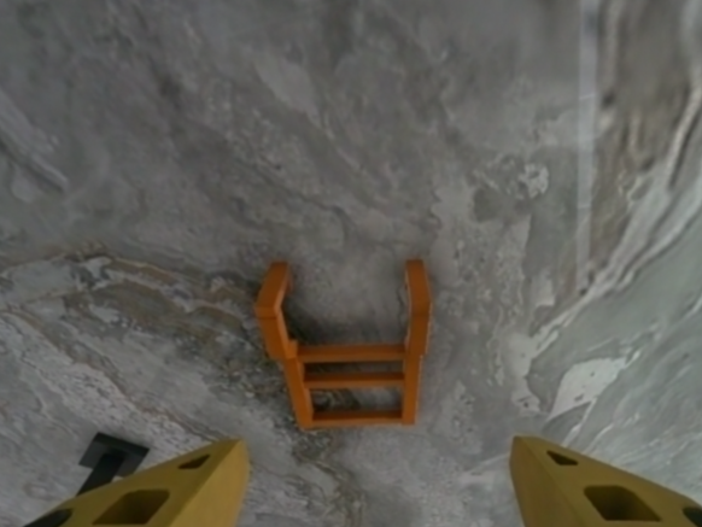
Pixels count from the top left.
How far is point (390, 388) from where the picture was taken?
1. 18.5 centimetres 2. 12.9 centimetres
2
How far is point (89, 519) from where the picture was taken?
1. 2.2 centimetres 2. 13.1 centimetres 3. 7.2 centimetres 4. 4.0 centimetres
3
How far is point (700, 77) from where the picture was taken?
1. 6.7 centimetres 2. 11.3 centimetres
1
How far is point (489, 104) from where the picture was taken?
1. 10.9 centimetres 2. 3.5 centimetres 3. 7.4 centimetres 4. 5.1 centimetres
3
